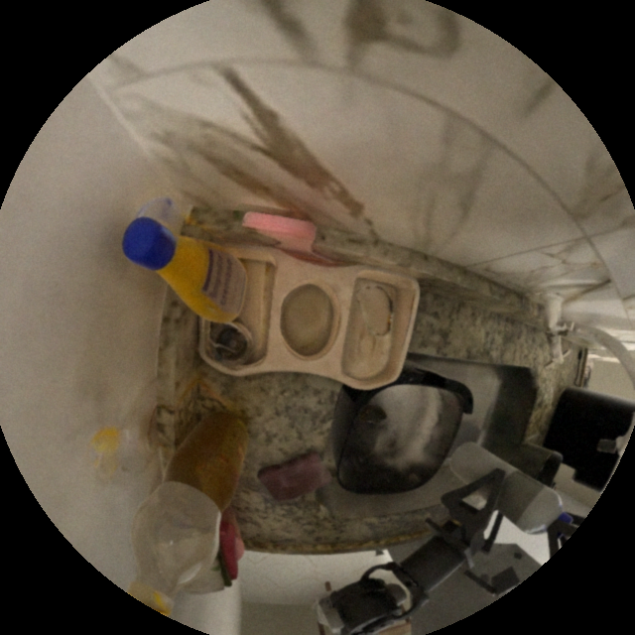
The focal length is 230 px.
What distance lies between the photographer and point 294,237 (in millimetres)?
175

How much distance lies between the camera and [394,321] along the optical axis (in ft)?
0.972

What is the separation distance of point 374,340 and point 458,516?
9.33 inches

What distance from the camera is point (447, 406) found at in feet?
1.255

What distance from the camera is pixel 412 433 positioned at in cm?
46.0

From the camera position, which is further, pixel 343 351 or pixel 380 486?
pixel 380 486

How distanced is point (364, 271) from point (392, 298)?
0.071 metres

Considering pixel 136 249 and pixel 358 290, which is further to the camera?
pixel 358 290

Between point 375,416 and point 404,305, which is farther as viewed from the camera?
point 375,416

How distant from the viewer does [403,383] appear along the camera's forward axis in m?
0.312

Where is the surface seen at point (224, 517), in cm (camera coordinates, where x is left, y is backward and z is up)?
(13.4, -22.5, -28.9)

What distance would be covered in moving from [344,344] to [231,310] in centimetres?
14.3

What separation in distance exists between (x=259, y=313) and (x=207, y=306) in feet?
0.330

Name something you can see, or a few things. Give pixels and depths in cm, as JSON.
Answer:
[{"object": "yellow bottle", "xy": [217, 293], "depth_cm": 17.9}, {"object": "purple sponge", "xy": [307, 474], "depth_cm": 26.8}, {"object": "black air fryer basket", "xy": [401, 443], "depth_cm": 46.3}, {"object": "pink block", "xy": [298, 240], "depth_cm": 18.3}]

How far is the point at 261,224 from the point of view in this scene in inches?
6.10

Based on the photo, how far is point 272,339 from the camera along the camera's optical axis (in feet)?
0.818

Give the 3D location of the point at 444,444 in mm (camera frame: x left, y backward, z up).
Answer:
(-251, -359, -249)

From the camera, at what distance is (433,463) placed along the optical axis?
0.361 metres
